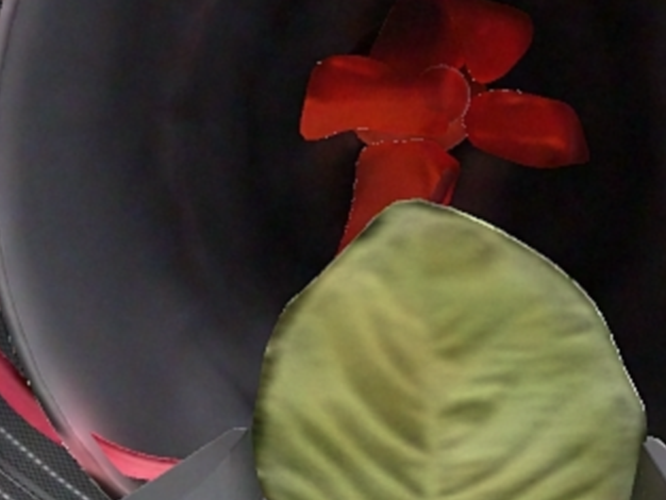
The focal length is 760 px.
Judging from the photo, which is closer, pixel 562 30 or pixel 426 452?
pixel 426 452

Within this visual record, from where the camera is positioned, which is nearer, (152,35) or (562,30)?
(152,35)

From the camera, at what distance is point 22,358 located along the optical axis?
0.140 m

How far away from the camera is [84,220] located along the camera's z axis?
0.166 meters

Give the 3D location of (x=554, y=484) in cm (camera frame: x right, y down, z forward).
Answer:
(3.1, 3.5, 10.5)

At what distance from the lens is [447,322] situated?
0.095 m

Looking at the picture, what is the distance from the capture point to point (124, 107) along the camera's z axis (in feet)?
0.590

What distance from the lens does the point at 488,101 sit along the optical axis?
0.222 m

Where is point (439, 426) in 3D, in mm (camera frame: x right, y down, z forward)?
(14, 24, 102)

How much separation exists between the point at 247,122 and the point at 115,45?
80mm

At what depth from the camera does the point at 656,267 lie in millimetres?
225

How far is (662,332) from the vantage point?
217 mm

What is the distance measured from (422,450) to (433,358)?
0.053 feet

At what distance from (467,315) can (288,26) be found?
0.166 metres

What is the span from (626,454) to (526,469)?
14 millimetres

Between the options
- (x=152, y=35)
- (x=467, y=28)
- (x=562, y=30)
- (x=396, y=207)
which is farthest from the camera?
(x=562, y=30)

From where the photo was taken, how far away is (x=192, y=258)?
0.211m

